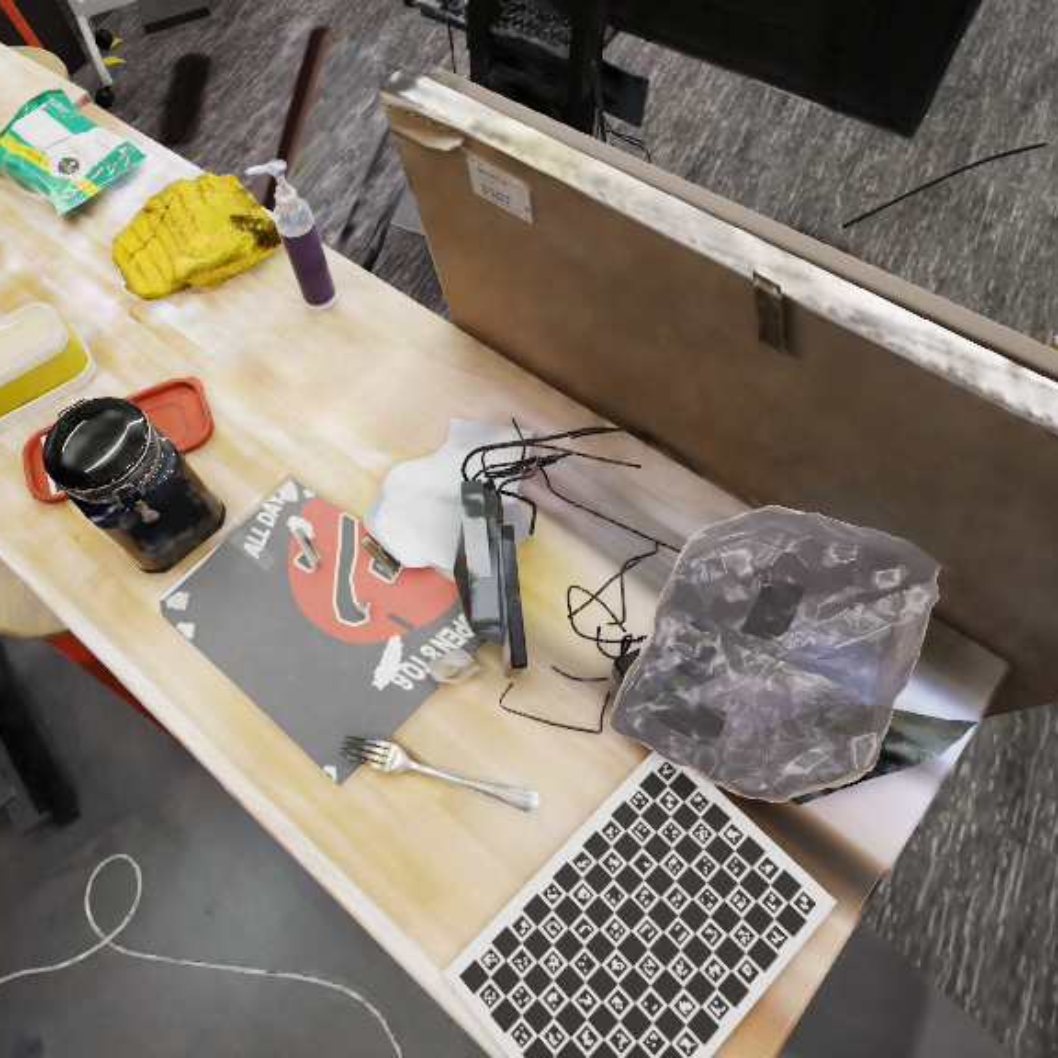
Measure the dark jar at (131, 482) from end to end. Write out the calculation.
Physical size: about 20.7 cm
Opposite edges: (64, 409), (194, 550)
Apparent size = sqrt((194 - 64)^2 + (550 - 409)^2) = 192 px
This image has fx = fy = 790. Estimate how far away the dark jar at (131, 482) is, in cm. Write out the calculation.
Depth = focal length * physical size / apparent size = 790 * 20.7 / 192 = 85.2 cm
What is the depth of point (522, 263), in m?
0.786
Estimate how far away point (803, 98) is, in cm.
139.1
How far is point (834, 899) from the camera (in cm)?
70.4
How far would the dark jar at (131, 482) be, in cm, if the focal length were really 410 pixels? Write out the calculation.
Depth = focal length * physical size / apparent size = 410 * 20.7 / 192 = 44.2 cm
